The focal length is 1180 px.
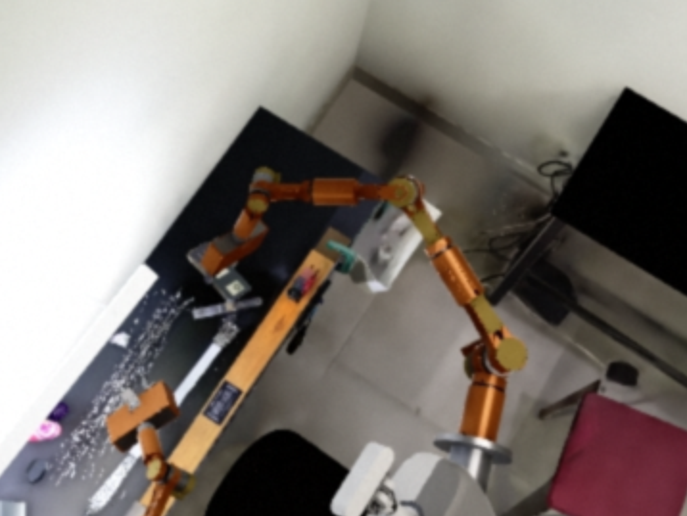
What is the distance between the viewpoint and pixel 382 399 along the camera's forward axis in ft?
12.151

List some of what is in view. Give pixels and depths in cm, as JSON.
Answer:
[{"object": "long wooden plank", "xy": [281, 321], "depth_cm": 285.7}, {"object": "cushioned stool", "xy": [622, 455], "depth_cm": 324.8}]

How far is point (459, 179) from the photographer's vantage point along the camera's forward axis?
3.992m

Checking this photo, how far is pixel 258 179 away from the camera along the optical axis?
8.577 ft

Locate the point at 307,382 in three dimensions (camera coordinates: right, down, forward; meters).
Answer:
(-0.112, 0.392, 3.695)

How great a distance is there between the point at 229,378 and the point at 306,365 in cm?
93.3

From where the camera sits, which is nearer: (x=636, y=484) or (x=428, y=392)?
(x=636, y=484)

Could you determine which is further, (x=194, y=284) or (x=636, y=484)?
(x=636, y=484)

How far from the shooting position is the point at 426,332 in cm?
379.5

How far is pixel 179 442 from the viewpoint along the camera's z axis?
2777mm

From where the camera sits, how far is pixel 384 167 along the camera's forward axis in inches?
156.50

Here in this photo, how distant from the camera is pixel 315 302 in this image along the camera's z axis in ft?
9.637

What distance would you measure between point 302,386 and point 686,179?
51.48 inches

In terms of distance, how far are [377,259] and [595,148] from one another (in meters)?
0.656

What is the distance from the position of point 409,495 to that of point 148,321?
0.861 metres

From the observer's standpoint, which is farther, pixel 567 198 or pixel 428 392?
pixel 428 392

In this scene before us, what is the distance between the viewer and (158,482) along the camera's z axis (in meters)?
2.446

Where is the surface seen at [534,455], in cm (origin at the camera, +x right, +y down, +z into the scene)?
(59.5, 61.7, 370.0)
